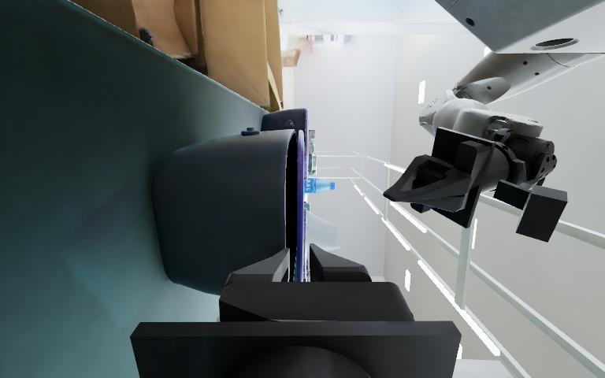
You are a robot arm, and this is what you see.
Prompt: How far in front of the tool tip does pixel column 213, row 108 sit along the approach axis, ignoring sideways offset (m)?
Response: 0.177 metres

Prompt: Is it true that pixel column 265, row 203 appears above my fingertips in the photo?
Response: yes

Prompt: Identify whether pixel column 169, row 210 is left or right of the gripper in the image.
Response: left

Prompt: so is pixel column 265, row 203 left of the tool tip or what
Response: yes

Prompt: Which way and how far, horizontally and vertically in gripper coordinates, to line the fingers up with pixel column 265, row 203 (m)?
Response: left 0.023 metres / up 0.035 metres

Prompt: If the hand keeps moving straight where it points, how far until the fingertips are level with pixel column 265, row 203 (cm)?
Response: 0.6 centimetres

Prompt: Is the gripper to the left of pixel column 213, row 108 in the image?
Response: no

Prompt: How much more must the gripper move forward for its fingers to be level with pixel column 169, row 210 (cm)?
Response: 1.8 centimetres

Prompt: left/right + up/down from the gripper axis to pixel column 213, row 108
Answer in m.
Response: left 0.104 metres / up 0.089 metres

